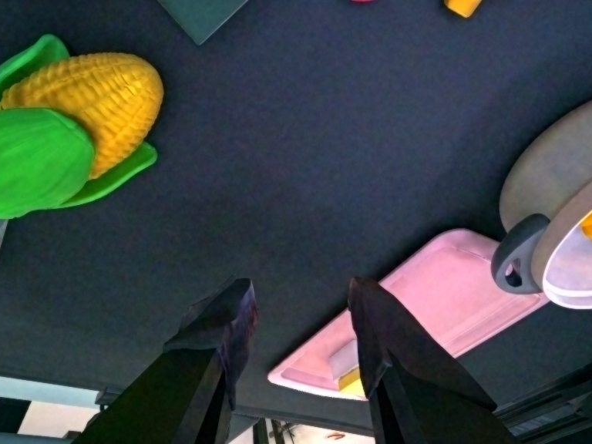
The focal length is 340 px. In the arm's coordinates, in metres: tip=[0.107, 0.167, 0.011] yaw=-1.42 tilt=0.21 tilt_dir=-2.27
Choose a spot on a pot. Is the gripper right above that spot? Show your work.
Pot: at (546, 168)
Spot straight below the gripper: (277, 141)
Gap right in the image: about 0.128 m
Gap up in the image: about -0.010 m
Image right, in the arm's axes = (cos(yaw), sin(yaw)) = (cos(-1.42), sin(-1.42)) = (0.150, -0.989)
Image up, in the arm's axes = (-sin(yaw), cos(yaw)) = (0.989, 0.150)
Move = gap right * image right + gap up * image up = 0.128 * (0.150, -0.989) + (-0.010) * (0.989, 0.150) = (0.009, -0.128) m
New position = tip + move = (0.107, 0.167) + (0.009, -0.128) = (0.116, 0.039) m
Length of the move = sqrt(0.009^2 + (-0.128)^2) = 0.128 m
Lined up (within 0.02 m)? 0.128 >= 0.02, so no
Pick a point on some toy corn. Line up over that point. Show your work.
Toy corn: at (18, 179)
Spot straight below the gripper: (277, 141)
Gap right in the image: about -0.086 m
Gap up in the image: about 0.017 m (as if seen from straight overhead; perspective puts the point's pixel below the landing spot)
Image right, in the arm's axes = (cos(yaw), sin(yaw)) = (cos(-1.42), sin(-1.42)) = (0.150, -0.989)
Image up, in the arm's axes = (-sin(yaw), cos(yaw)) = (0.989, 0.150)
Move = gap right * image right + gap up * image up = -0.086 * (0.150, -0.989) + 0.017 * (0.989, 0.150) = (0.004, 0.088) m
New position = tip + move = (0.107, 0.167) + (0.004, 0.088) = (0.111, 0.255) m
Length of the move = sqrt(0.004^2 + 0.088^2) = 0.088 m
Lined up already (within 0.02 m)? 0.088 >= 0.02, so no
